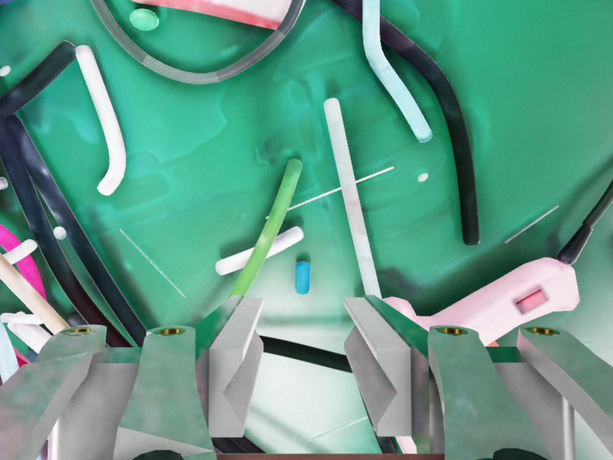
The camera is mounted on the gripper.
I'd like to know the vertical offset, gripper frame, from my fingers' line to the black strip at pixel (453, 120). (Unit: mm)
85 mm up

Quick check: fingertips to the black strip at pixel (453, 120), along the approach axis, how far (mm)?
36 mm

Using the camera on my hand, how far up or down is pixel (539, 264) from where I point (mm)?
17 mm up

Estimate how far the black strip at pixel (453, 120) sits to the left or right of the gripper tips. (Unit: mm)
71 mm to the right

In the approach direction, what's the distance between the fingertips and pixel (539, 264) (mm)?
44 mm

